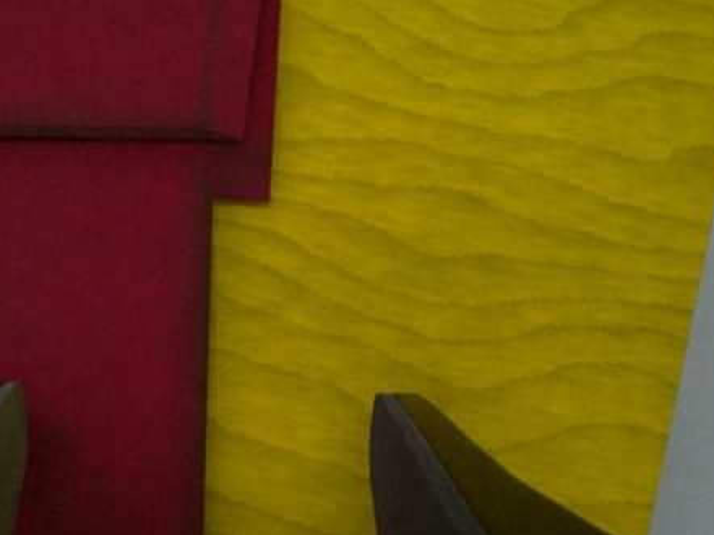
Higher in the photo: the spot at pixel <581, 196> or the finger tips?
the spot at pixel <581, 196>
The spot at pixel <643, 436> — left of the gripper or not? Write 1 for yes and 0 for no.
0
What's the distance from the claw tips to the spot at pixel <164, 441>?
2.8cm
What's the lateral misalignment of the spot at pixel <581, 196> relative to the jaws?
5.3cm to the right
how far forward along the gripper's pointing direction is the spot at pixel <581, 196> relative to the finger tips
3.8cm
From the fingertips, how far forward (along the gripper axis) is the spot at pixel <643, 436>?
1.1cm
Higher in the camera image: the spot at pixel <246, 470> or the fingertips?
the fingertips
